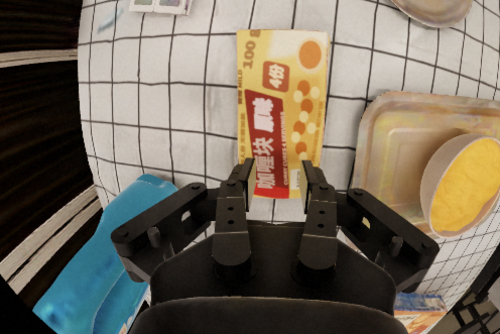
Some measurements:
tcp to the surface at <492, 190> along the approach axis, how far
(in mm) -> 8 mm
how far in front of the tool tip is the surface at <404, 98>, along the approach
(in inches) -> 1.7 in
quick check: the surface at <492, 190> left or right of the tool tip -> right
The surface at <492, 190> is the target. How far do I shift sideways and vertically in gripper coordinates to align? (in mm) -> right: 243 mm; down: 36 mm
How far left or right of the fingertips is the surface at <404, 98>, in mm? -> right: 113 mm
